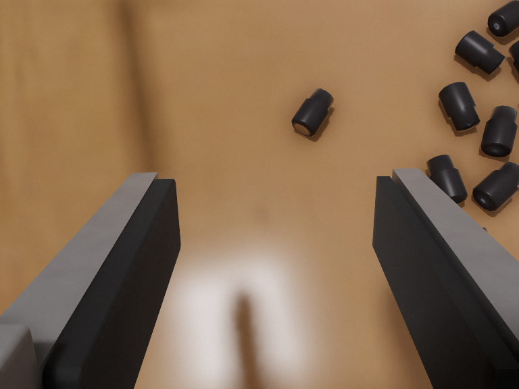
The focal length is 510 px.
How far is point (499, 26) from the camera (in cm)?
15.1
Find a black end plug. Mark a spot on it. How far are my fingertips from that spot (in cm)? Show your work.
Where the fingertips would meet: at (275, 211), depth ~ 8.3 cm
Black end plug: at (484, 59), depth ~ 14.6 cm
Forward = object depth - fingertip depth = 14.6 - 8.3 = 6.3 cm
Right of the fingertips ~ 6.2 cm
Down from the fingertips ~ -4.1 cm
Distance = sqrt(forward**2 + right**2 + down**2) = sqrt(6.3**2 + 6.2**2 + (-4.1)**2) = 9.7 cm
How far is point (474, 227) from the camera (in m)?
0.06
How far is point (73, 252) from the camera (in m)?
0.06
